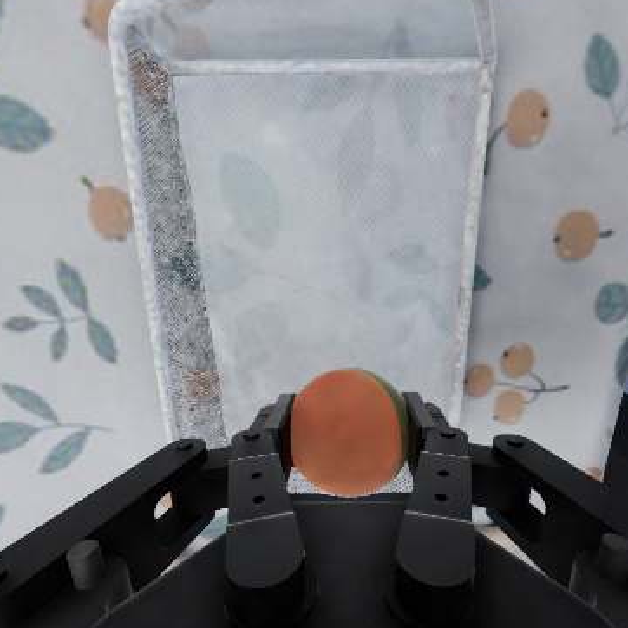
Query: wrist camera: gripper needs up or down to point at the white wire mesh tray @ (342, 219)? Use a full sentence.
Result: In the gripper's camera frame, the direction toward the white wire mesh tray @ (342, 219) is up.
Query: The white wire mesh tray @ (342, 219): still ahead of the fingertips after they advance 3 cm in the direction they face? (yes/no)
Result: Yes
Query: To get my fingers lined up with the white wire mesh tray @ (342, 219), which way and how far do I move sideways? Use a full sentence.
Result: Measured sideways from the fingers, the position of the white wire mesh tray @ (342, 219) is 0.3 cm left.
